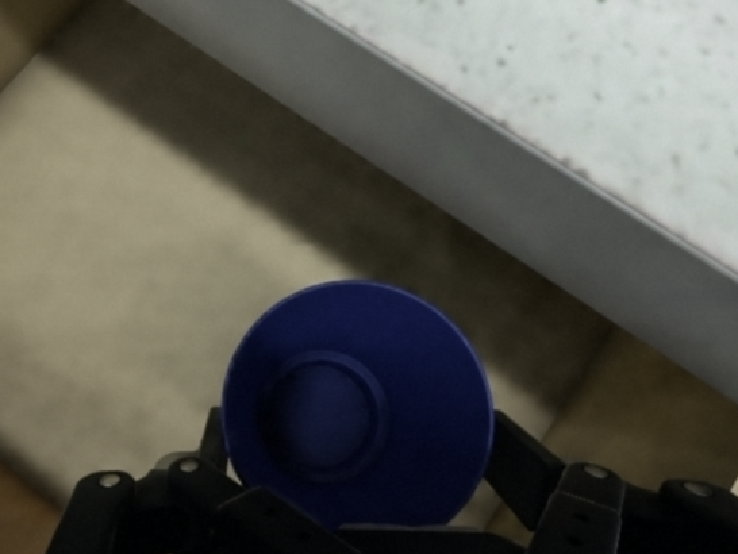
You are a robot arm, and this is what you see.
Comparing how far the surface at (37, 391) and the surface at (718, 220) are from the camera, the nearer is the surface at (718, 220).
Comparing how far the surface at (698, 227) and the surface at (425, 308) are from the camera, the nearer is the surface at (698, 227).
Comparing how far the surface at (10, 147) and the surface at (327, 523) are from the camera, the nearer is the surface at (327, 523).
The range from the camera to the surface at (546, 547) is 83 millimeters.
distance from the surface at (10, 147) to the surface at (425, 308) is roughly 259 millimeters
